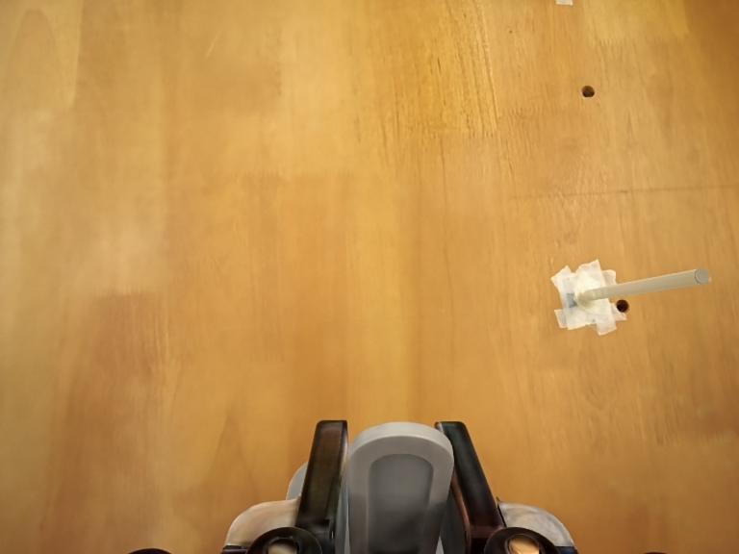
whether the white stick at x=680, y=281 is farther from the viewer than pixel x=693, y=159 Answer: Nope.
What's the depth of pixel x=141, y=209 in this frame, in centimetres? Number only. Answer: 35.0
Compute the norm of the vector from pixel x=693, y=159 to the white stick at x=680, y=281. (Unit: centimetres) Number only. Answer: 16.0
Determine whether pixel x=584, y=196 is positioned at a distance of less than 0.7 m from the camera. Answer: Yep.
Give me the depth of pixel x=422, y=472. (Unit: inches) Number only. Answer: 3.6
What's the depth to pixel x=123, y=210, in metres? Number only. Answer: 0.350
